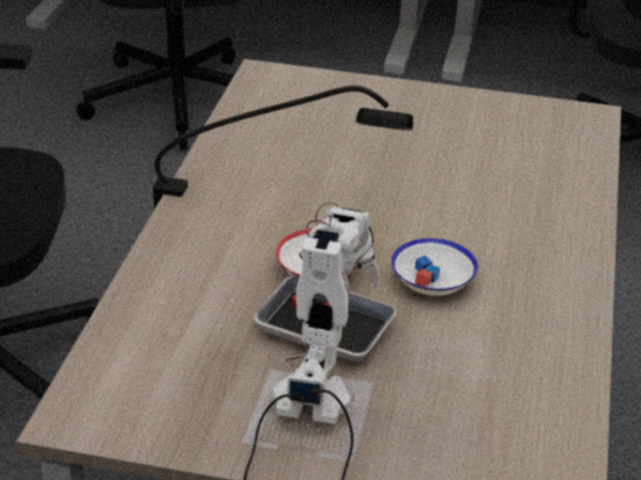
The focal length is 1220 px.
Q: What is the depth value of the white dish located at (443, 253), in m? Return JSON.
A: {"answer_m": 2.03}
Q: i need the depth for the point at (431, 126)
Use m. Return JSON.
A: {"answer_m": 2.42}
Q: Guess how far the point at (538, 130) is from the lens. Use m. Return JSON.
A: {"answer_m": 2.42}
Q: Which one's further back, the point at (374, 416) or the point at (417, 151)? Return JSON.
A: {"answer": "point at (417, 151)"}
